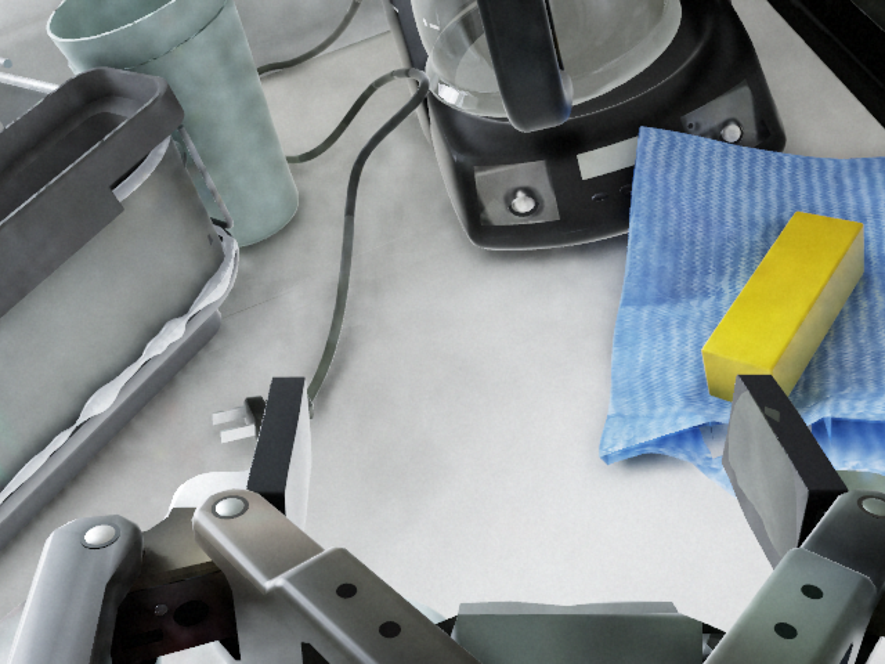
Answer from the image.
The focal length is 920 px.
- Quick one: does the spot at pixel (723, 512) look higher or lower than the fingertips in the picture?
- The spot at pixel (723, 512) is lower in the picture.
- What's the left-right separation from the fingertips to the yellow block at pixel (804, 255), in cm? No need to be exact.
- Just about 13 cm to the right.
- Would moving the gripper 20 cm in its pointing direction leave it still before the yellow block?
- nope
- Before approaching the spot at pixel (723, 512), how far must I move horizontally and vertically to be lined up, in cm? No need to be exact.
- 9 cm to the right and 10 cm down, then it's aligned.
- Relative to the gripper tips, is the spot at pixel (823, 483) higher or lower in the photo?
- In the photo, the spot at pixel (823, 483) appears lower than the gripper tips.
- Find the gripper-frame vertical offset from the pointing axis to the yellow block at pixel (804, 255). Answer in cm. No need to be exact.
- The TCP, moving up or down in the tool frame to center on the yellow block at pixel (804, 255), needs to go 3 cm down.
